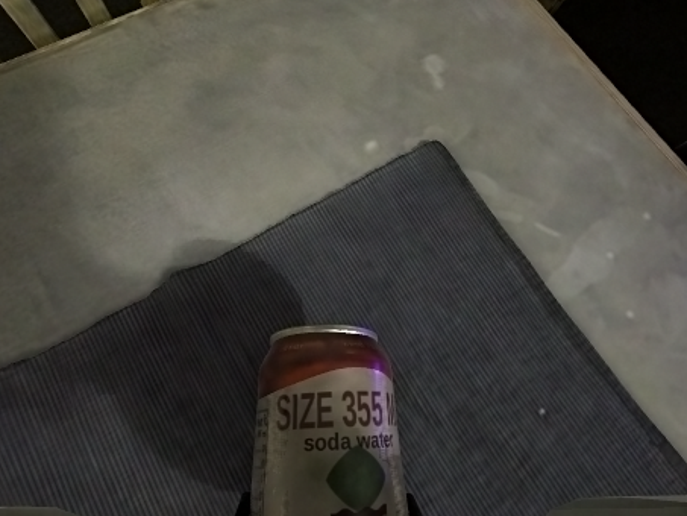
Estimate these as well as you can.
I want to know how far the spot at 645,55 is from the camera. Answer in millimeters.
1370 millimeters
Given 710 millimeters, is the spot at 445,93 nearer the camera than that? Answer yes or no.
yes
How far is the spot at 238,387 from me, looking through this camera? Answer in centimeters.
20.7 centimeters
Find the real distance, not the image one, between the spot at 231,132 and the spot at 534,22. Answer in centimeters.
28.4 centimeters
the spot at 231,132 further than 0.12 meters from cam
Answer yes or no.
yes
